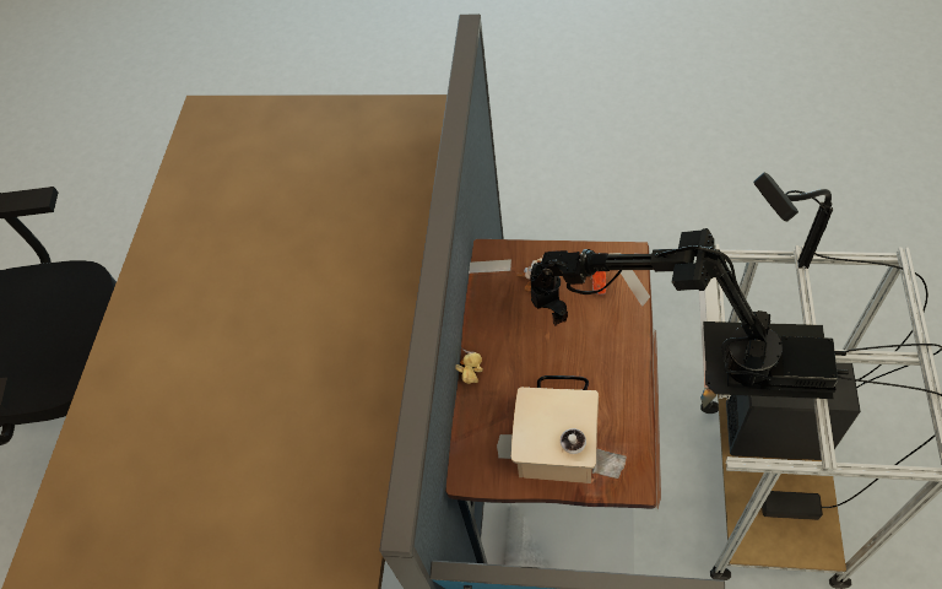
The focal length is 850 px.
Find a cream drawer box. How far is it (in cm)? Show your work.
Pixel: (534, 447)
Edges: (552, 479), (556, 389)
Size in the image = √((556 - 552)² + (479 - 389)²) = 90 px
Real size ≈ 17.0 cm
Distance from the camera = focal length · real size / size in the image = 850 · 17.0 / 90 = 160.6 cm
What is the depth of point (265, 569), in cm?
164.1
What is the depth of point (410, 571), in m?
1.387
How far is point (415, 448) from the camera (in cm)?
139.2
